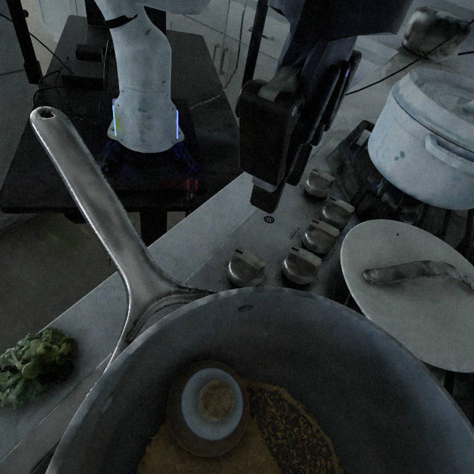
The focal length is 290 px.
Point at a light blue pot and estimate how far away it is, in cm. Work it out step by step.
Pixel: (418, 170)
Opposite edges: (399, 189), (441, 136)
Apparent size = sqrt((441 - 399)^2 + (189 - 136)^2) = 68 px
Real size: about 9.9 cm
Distance = focal length * real size / apparent size = 290 * 9.9 / 68 = 42.2 cm
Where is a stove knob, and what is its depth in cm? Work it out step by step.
Pixel: (241, 271)
Opposite edges: (229, 261), (262, 278)
Apparent size = sqrt((262 - 229)^2 + (278 - 261)^2) = 37 px
Real size: about 4.3 cm
Distance = focal length * real size / apparent size = 290 * 4.3 / 37 = 33.7 cm
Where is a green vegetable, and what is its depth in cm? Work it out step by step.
Pixel: (41, 366)
Opposite edges: (17, 341), (50, 389)
Apparent size = sqrt((50 - 17)^2 + (389 - 341)^2) = 58 px
Real size: about 5.2 cm
Distance = focal length * real size / apparent size = 290 * 5.2 / 58 = 26.0 cm
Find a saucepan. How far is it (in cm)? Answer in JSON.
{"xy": [390, 384], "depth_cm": 18.5}
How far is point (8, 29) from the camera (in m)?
0.932
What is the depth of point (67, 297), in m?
1.250
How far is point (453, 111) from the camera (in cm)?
43.5
